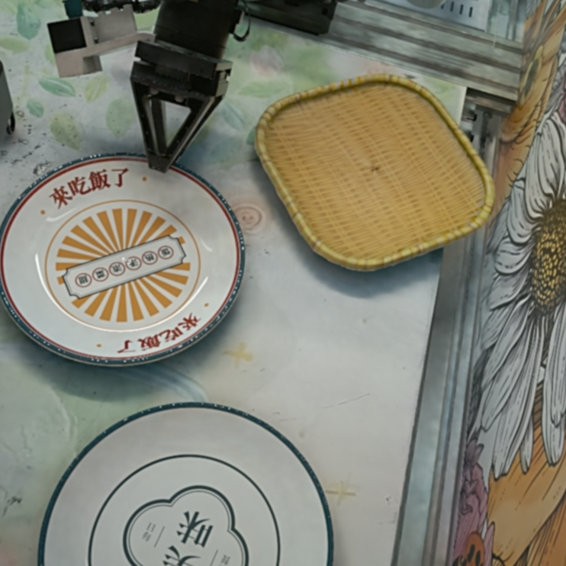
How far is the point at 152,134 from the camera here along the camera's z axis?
0.662m

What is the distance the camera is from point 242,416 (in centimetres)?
60.3

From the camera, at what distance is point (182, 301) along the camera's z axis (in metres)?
0.661

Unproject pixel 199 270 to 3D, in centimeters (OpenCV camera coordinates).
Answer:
(-7.0, -1.1, 67.6)

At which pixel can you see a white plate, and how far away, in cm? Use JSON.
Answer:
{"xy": [78, 228], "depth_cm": 68.1}

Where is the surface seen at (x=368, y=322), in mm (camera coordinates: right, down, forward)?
(73, 34, 682)

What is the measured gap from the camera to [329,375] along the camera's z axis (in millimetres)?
654

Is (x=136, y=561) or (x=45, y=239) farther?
(x=45, y=239)

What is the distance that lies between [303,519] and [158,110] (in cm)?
36.8

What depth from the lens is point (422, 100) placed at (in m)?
0.788

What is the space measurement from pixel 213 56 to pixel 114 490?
13.73 inches

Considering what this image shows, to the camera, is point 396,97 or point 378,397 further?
point 396,97

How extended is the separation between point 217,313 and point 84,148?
0.699 feet

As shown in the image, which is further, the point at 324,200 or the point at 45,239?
the point at 324,200

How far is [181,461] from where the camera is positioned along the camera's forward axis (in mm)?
599

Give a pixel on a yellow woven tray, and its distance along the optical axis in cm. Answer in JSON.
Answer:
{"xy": [411, 169], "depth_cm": 74.8}

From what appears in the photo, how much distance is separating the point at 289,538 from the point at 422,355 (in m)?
0.191

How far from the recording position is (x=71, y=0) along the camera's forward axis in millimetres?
663

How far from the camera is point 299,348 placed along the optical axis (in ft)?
2.174
